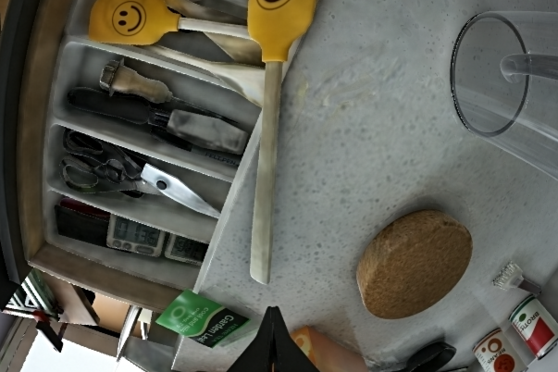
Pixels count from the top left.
offset from gripper axis to the green packet at 193,315 = left: 7.4cm / down: 6.2cm
the scissors at 109,180 height off gripper centerline, wrist view = up: 5.5cm
finger alignment to the surface at 448,111 = right: 13.3cm / up: 12.0cm
the brown round disc at 429,261 distance from fingertips = 14.6cm
claw alignment to the surface at 366,339 = right: 11.5cm / down: 13.6cm
the scissors at 109,180 sideways distance from gripper = left: 20.0cm
